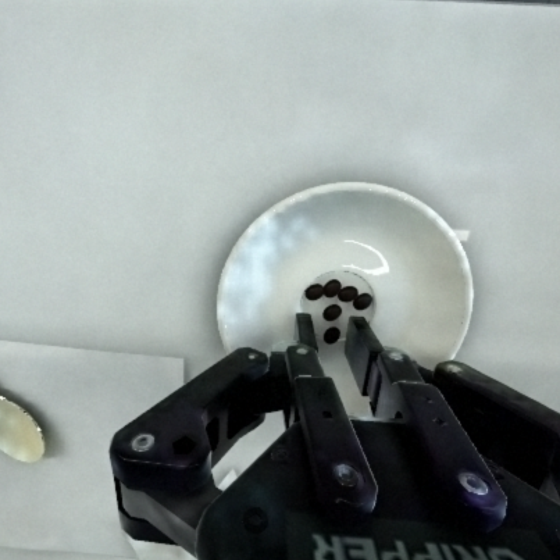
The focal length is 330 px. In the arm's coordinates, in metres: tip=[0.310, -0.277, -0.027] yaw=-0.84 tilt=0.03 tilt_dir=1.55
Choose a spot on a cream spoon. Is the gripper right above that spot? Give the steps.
Cream spoon: at (17, 427)
Going straight down, the gripper lands at: (325, 327)
Offset right in the image ≈ -0.185 m
Offset up in the image ≈ -0.083 m
Image right, in the arm's axes = (cos(yaw), sin(yaw)) = (cos(-0.84), sin(-0.84)) = (0.667, -0.745)
Image up, in the arm's axes = (-sin(yaw), cos(yaw)) = (0.745, 0.667)
Move = offset right * image right + offset up * image up = -0.185 * (0.667, -0.745) + (-0.083) * (0.745, 0.667) = (-0.185, 0.082) m
New position = tip + move = (0.310, -0.277) + (-0.185, 0.082) = (0.125, -0.195) m
Distance to move = sqrt((-0.185)^2 + 0.082^2) = 0.202 m
Lined up (within 0.02 m)? 0.202 >= 0.02, so no
